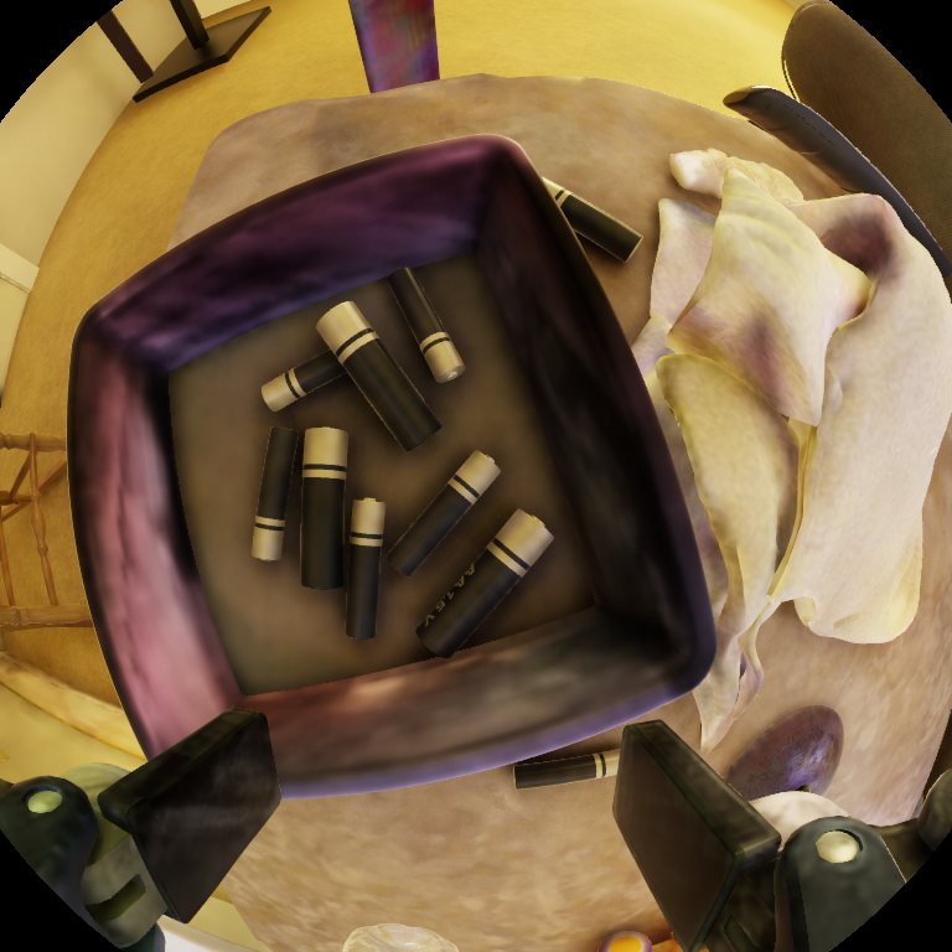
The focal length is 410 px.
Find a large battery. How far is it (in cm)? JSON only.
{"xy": [507, 570], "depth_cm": 11.4}
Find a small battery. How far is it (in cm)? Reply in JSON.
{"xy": [360, 572], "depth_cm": 11.7}
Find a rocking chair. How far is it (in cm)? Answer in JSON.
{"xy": [66, 612], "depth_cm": 47.1}
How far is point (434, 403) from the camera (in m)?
0.13
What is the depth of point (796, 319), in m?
0.07
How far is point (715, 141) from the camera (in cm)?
15.7
